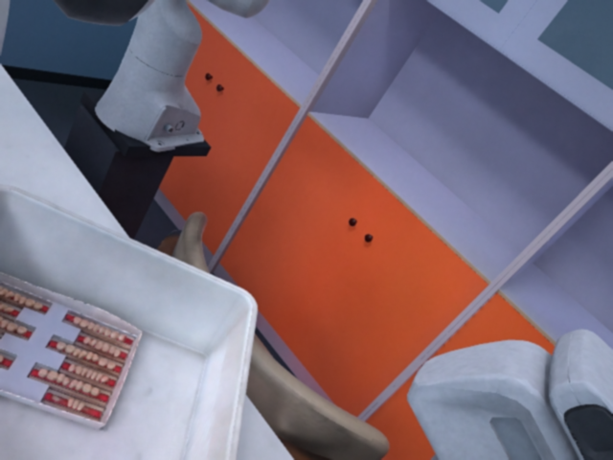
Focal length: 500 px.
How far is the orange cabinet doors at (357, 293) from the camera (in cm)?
170.8
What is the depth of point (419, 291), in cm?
148.3
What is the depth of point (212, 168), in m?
1.933
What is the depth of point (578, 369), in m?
0.230
